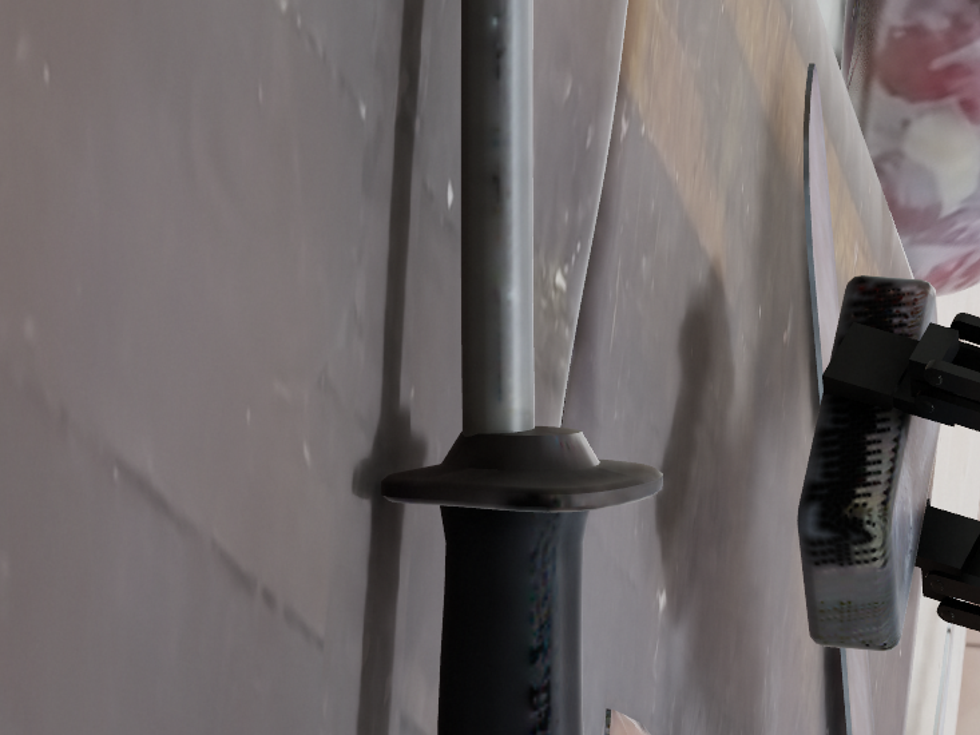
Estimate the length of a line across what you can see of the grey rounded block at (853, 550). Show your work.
Physical size ≈ 5.7 cm
Endpoints: (836, 646), (880, 407)
Apparent size = sqrt((880 - 836)^2 + (646 - 407)^2) = 243 px
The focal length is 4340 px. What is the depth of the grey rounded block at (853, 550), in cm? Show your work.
Depth = focal length * physical size / apparent size = 4340 * 5.7 / 243 = 101.8 cm
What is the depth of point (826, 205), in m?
1.18
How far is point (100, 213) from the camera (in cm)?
57.7
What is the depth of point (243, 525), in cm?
65.4
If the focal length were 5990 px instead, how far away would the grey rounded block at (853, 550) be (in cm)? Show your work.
Depth = focal length * physical size / apparent size = 5990 * 5.7 / 243 = 140.5 cm
